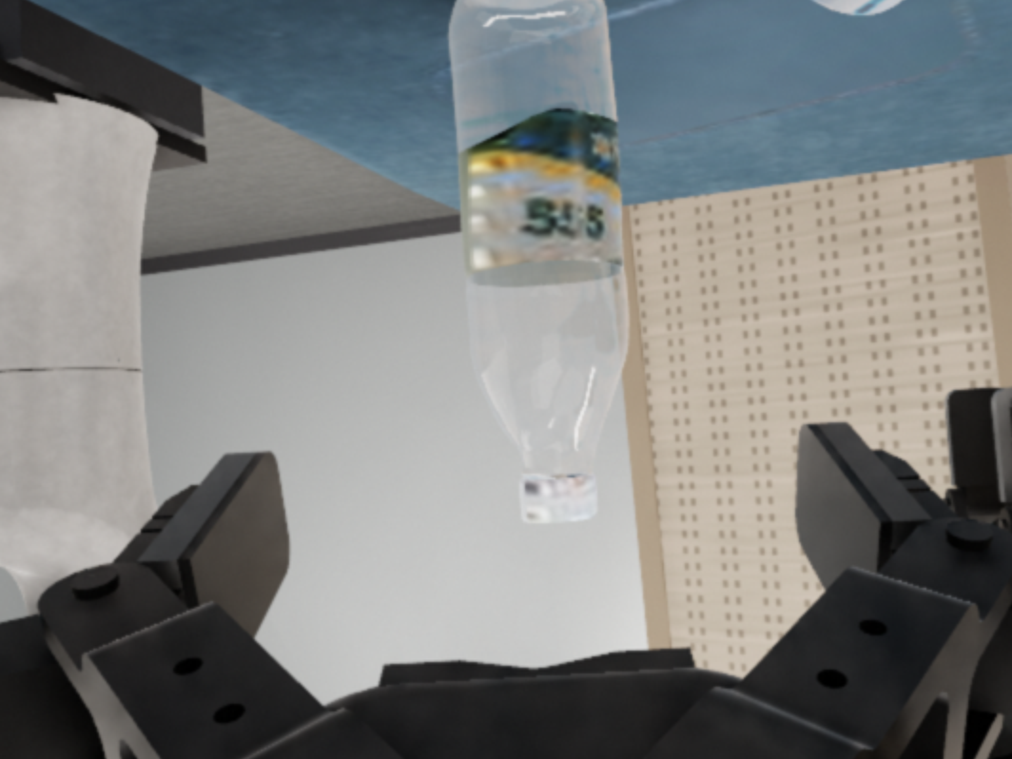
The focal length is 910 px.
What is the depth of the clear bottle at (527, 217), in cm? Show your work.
True size ≈ 6.6 cm
Edges: (460, 222), (621, 212)
Size in the image = √((621 − 460)² + (222 − 212)²) = 161 px
Distance = focal length × true size ÷ size in the image = 910 × 6.6 ÷ 161 = 37.3 cm
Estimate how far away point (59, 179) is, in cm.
47.2
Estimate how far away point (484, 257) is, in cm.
35.8
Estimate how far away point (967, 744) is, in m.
0.102
